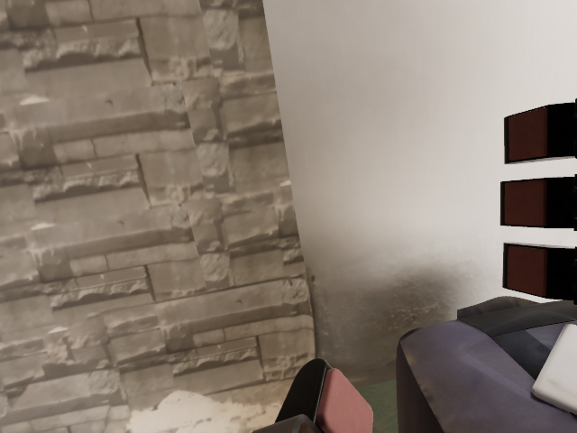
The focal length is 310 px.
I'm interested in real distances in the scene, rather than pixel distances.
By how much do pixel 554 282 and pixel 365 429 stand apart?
0.419 ft

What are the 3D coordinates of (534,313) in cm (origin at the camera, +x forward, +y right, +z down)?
(36.3, 28.6, 11.3)

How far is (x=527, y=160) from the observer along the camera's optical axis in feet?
0.536

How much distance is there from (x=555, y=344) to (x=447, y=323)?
0.334 feet

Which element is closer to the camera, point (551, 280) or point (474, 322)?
point (551, 280)

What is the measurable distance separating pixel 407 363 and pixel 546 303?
19.3cm

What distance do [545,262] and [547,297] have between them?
1.7 cm

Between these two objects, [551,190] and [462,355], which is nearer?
[551,190]

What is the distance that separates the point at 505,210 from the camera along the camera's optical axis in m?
0.177

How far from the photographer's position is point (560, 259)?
155mm

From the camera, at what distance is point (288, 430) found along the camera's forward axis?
0.083 meters

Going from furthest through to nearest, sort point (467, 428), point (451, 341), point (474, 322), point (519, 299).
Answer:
point (519, 299), point (474, 322), point (451, 341), point (467, 428)

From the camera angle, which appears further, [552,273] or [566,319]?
[566,319]

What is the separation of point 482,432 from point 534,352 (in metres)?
0.103

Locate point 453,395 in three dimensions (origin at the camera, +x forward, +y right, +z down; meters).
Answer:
(0.296, 0.156, 0.170)

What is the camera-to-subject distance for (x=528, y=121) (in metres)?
0.160

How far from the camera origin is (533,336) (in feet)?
1.061

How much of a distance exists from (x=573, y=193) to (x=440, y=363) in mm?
242

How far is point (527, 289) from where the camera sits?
0.163 metres

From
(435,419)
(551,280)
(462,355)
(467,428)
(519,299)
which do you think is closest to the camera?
(551,280)

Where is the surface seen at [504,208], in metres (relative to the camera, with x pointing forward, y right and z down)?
(0.180, 0.125, -0.004)

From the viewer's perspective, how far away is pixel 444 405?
0.974 feet

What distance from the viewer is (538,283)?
15.8 centimetres
